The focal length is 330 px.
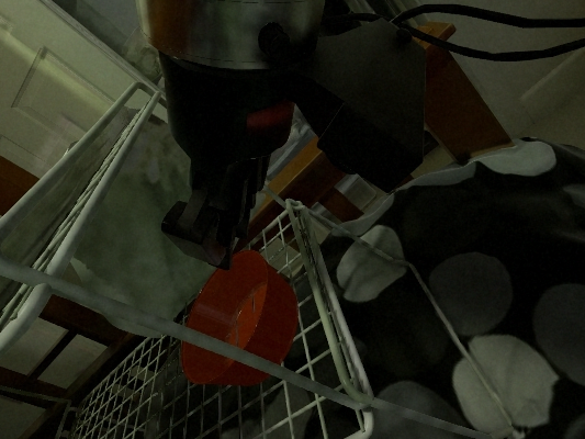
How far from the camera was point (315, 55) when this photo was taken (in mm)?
162

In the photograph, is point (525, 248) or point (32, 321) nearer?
point (32, 321)

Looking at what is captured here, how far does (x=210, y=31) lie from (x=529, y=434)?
34.6 centimetres

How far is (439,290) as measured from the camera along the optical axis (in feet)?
1.294

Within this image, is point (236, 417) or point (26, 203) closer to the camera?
point (26, 203)

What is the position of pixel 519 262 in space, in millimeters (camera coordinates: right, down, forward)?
(227, 44, 348)

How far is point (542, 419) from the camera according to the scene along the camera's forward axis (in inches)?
10.24

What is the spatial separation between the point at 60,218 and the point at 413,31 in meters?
0.280

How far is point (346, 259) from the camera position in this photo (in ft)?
1.527

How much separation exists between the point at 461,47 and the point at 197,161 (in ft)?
0.679

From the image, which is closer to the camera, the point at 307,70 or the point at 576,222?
the point at 307,70

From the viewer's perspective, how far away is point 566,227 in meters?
0.399

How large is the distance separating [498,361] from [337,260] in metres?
0.217

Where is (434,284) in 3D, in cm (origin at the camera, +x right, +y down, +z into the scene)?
(16.6, 7.7, 40.3)

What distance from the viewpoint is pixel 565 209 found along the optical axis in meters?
0.434

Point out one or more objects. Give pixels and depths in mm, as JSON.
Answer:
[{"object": "white wire rack", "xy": [323, 308], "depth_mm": 236}]

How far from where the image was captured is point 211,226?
188 millimetres

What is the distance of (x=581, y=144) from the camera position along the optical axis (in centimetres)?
122.6
